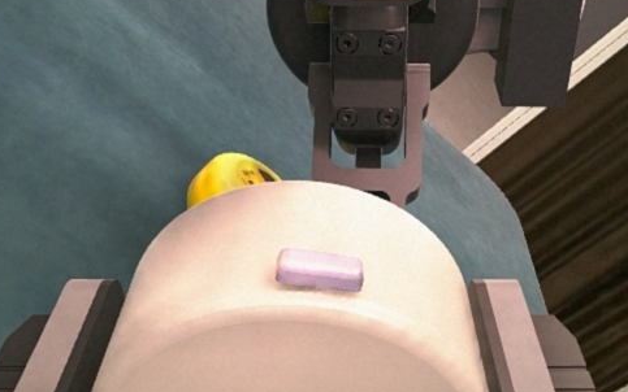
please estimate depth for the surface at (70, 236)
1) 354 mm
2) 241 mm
1
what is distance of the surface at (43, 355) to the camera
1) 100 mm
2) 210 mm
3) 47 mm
1
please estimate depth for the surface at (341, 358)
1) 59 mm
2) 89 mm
2
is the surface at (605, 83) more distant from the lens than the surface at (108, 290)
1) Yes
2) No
1
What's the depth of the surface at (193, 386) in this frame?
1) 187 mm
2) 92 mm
2
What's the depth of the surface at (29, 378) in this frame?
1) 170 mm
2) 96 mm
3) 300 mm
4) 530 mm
2
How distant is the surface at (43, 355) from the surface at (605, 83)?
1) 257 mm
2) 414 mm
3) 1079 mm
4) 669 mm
3
